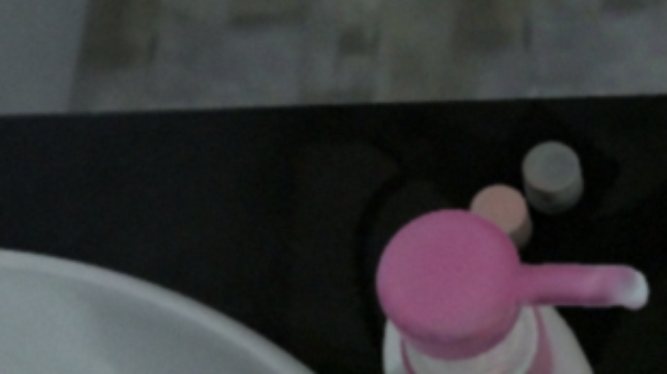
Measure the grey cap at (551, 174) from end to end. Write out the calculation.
Real size ≈ 3.0 cm
Edges: (545, 143), (559, 213)
Size in the image = √((559 - 545)² + (213 - 143)²) = 71 px
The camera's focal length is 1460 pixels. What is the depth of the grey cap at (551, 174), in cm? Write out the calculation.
Depth = focal length × real size / size in the image = 1460 × 3.0 / 71 = 61.7 cm
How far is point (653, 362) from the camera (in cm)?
57.5
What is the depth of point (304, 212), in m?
0.619
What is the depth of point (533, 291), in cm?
31.6
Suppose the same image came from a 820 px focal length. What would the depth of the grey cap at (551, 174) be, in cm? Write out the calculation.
Depth = focal length × real size / size in the image = 820 × 3.0 / 71 = 34.6 cm
